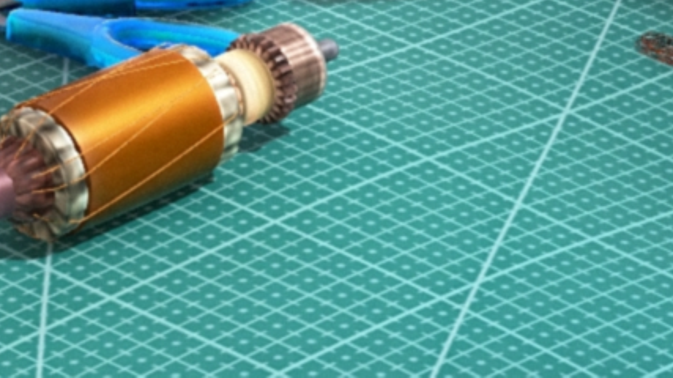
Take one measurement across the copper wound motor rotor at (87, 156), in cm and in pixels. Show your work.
Actual size ≈ 3.3 cm
Opposite edges: (58, 86), (113, 218)
Size in pixels = √((113 − 58)² + (218 − 86)²) = 143 px
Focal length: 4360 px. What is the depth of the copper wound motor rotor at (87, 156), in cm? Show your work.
Distance = focal length × actual size ÷ size in pixels = 4360 × 3.3 ÷ 143 = 100.6 cm
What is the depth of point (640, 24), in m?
1.128
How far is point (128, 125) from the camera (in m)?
0.991
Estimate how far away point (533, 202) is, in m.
1.022
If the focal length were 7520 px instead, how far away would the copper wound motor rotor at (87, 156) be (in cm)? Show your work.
Distance = focal length × actual size ÷ size in pixels = 7520 × 3.3 ÷ 143 = 173.5 cm
